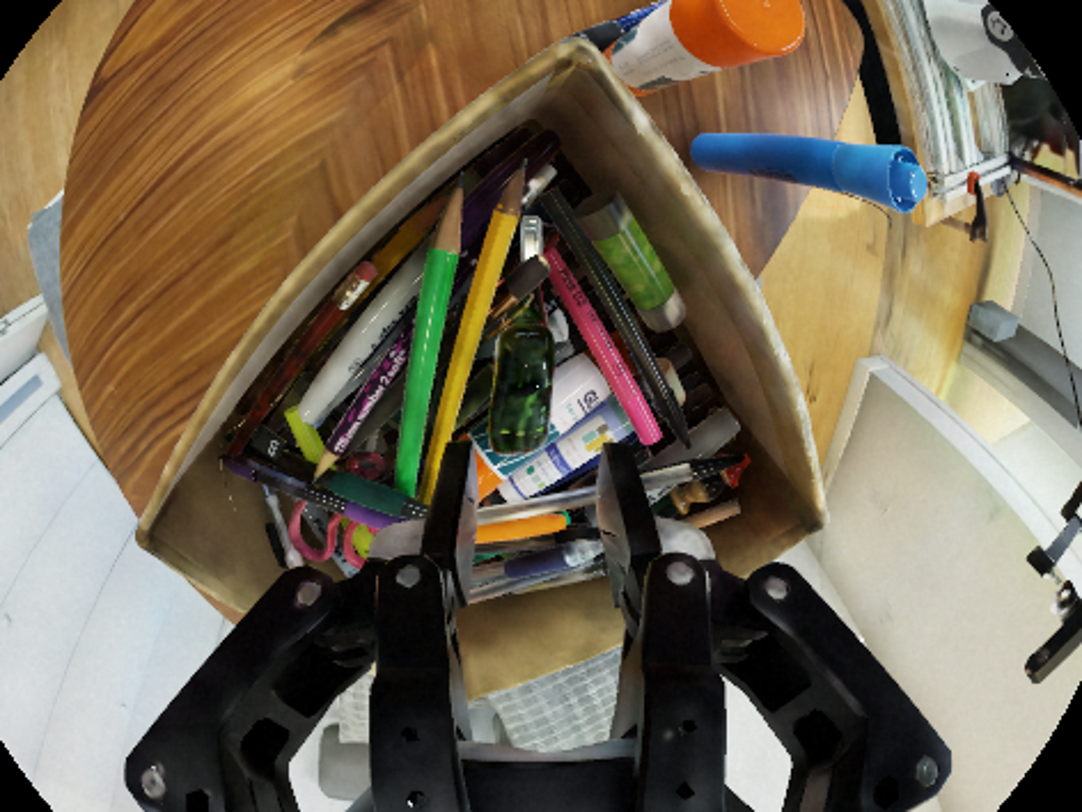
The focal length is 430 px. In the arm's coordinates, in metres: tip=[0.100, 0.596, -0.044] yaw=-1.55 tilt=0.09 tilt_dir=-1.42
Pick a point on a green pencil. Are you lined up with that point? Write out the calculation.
Green pencil: pixel (445, 253)
Going straight down, the gripper lands at: (527, 419)
Gap right in the image ≈ -0.023 m
Gap up in the image ≈ 0.050 m
Image right, in the arm's axes = (cos(yaw), sin(yaw)) = (cos(-1.55), sin(-1.55)) = (0.021, -1.000)
Image up, in the arm's axes = (-sin(yaw), cos(yaw)) = (1.000, 0.021)
Move = gap right × image right + gap up × image up = -0.023 × (0.021, -1.000) + 0.050 × (1.000, 0.021) = (0.050, 0.024) m
New position = tip + move = (0.100, 0.596) + (0.050, 0.024) = (0.150, 0.620) m
Distance to move = √(0.050² + 0.024²) = 0.055 m
Lined up (within 0.02 m)? 0.055 ≥ 0.02, so no
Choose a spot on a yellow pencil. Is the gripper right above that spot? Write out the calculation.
Yellow pencil: pixel (475, 313)
Going straight down, the gripper lands at: (527, 419)
Gap right in the image ≈ -0.014 m
Gap up in the image ≈ 0.031 m
Image right, in the arm's axes = (cos(yaw), sin(yaw)) = (cos(-1.55), sin(-1.55)) = (0.021, -1.000)
Image up, in the arm's axes = (-sin(yaw), cos(yaw)) = (1.000, 0.021)
Move = gap right × image right + gap up × image up = -0.014 × (0.021, -1.000) + 0.031 × (1.000, 0.021) = (0.031, 0.015) m
New position = tip + move = (0.100, 0.596) + (0.031, 0.015) = (0.131, 0.611) m
Distance to move = √(0.031² + 0.015²) = 0.034 m
Lined up (within 0.02 m)? 0.034 ≥ 0.02, so no
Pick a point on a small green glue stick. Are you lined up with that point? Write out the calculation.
Small green glue stick: pixel (649, 294)
Going straight down, the gripper lands at: (527, 419)
Gap right in the image ≈ 0.049 m
Gap up in the image ≈ 0.030 m
Image right, in the arm's axes = (cos(yaw), sin(yaw)) = (cos(-1.55), sin(-1.55)) = (0.021, -1.000)
Image up, in the arm's axes = (-sin(yaw), cos(yaw)) = (1.000, 0.021)
Move = gap right × image right + gap up × image up = 0.049 × (0.021, -1.000) + 0.030 × (1.000, 0.021) = (0.031, -0.048) m
New position = tip + move = (0.100, 0.596) + (0.031, -0.048) = (0.131, 0.548) m
Distance to move = √(0.031² + (-0.048)²) = 0.057 m
Lined up (within 0.02 m)? 0.057 ≥ 0.02, so no
